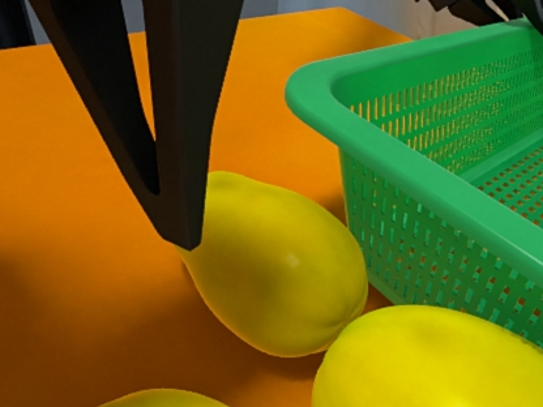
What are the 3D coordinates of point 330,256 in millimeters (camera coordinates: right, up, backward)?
(24, -20, -169)

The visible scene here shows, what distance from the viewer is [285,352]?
0.572 ft

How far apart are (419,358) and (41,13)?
0.13 m

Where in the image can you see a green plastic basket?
[531,118]

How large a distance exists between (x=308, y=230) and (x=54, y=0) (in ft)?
0.36

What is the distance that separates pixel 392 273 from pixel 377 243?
1.7 centimetres

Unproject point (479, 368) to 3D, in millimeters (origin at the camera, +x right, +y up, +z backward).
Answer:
(58, -46, -117)

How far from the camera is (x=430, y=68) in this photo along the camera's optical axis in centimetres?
23.7

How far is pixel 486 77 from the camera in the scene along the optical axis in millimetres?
277

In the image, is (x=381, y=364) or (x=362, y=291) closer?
(x=381, y=364)

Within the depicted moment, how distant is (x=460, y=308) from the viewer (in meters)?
0.18

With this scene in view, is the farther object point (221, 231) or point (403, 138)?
point (403, 138)

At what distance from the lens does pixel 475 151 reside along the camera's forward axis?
0.999 feet

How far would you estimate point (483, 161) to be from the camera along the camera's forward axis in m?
0.32

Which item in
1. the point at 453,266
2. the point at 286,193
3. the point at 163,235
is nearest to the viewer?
the point at 163,235

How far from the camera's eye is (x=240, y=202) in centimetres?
18.9

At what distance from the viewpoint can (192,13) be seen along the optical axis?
0.241 ft

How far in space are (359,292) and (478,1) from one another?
243 mm
